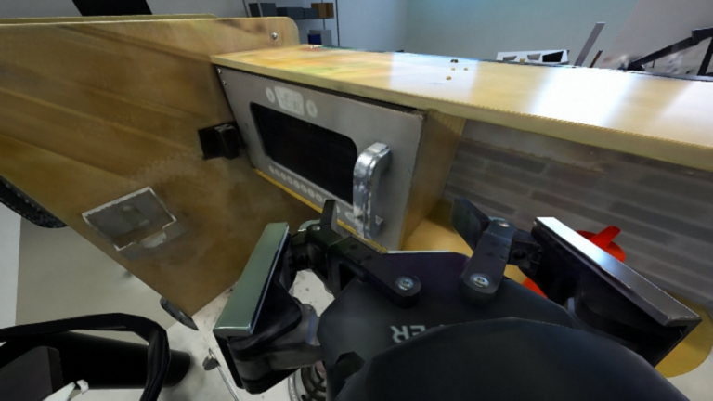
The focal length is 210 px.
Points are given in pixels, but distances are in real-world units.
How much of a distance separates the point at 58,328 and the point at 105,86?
0.290 meters

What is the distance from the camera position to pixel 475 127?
252 mm

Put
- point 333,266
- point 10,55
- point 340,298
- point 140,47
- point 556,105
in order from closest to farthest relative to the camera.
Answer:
point 340,298
point 333,266
point 556,105
point 10,55
point 140,47

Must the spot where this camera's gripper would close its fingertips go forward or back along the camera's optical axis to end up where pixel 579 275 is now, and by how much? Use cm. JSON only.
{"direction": "back", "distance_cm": 8.7}

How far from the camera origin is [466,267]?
78 millimetres

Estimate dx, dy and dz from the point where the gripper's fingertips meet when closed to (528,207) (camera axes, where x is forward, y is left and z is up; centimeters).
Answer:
(9.0, -18.1, -0.8)

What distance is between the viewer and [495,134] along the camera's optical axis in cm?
24.3

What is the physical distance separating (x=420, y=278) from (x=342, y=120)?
16.0 centimetres

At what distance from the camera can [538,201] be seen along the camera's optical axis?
250mm

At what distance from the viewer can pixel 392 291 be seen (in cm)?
7.0

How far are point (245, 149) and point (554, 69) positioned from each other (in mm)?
422

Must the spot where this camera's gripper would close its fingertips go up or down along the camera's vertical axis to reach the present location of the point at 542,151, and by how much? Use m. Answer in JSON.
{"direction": "up", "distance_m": 0.051}

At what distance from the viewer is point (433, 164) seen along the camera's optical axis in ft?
0.726

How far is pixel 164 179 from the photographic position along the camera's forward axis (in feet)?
1.012

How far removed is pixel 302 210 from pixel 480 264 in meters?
0.522

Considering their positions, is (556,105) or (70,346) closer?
(556,105)

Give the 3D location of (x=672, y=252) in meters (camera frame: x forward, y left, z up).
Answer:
(0.202, -0.296, -0.049)

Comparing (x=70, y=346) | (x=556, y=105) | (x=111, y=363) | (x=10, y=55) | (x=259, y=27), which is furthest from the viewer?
(x=111, y=363)

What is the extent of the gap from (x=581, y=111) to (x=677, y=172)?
157 millimetres

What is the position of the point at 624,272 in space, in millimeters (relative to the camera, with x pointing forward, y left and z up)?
(76, -95, -25)

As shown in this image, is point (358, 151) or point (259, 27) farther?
point (259, 27)

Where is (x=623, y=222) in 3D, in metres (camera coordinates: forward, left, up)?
(0.212, -0.264, -0.022)

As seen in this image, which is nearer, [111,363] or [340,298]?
[340,298]

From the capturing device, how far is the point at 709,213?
176 millimetres

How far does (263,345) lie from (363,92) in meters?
0.169

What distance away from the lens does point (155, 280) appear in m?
0.355

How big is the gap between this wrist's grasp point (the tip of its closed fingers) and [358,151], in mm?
63
